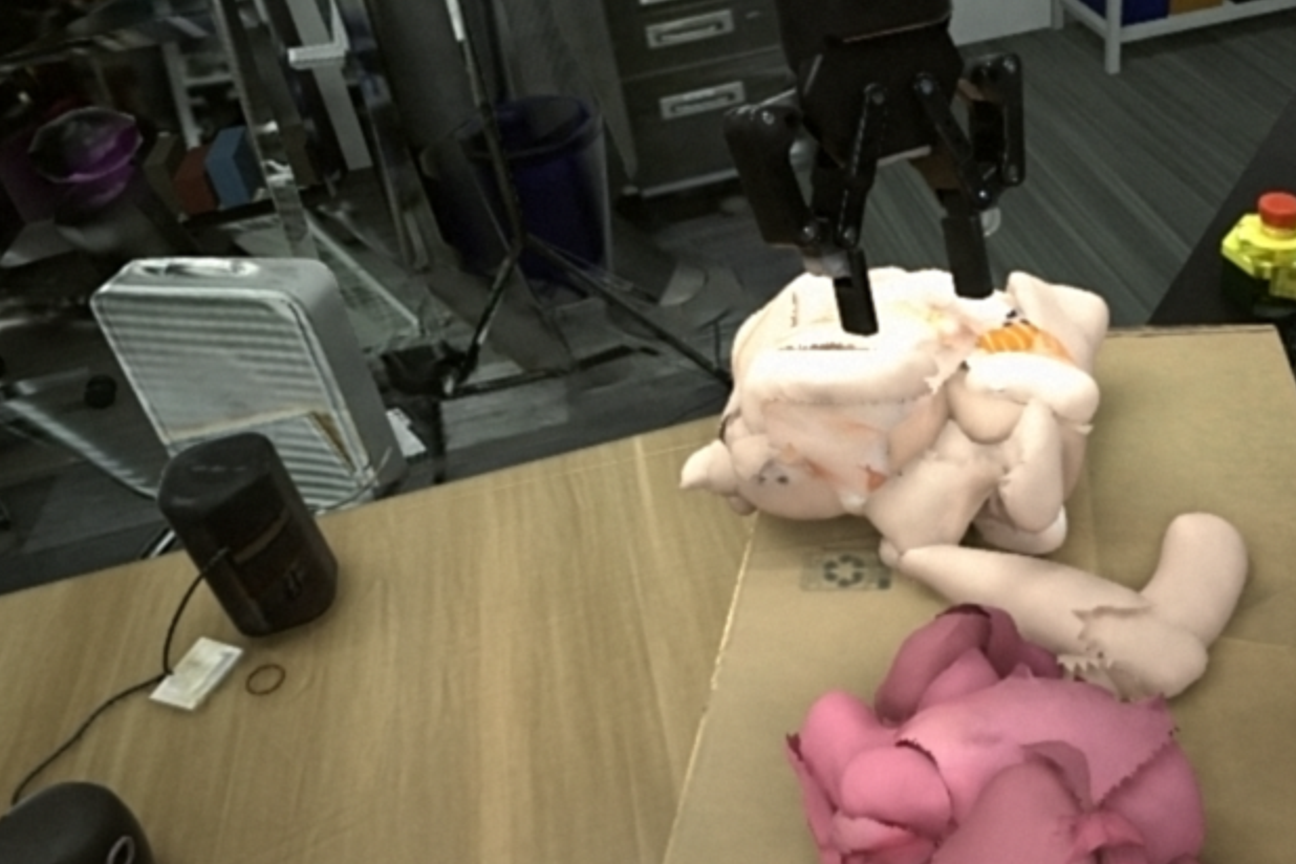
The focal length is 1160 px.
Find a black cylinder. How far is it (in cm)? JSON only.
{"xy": [277, 579], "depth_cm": 98.4}
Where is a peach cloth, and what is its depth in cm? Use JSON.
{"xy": [913, 416], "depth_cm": 63.4}
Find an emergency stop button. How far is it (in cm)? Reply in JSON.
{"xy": [1267, 277], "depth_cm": 111.8}
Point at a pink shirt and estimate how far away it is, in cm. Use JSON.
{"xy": [1009, 785], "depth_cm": 41.5}
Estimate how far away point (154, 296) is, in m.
1.94
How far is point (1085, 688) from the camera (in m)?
0.48
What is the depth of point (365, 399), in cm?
206.2
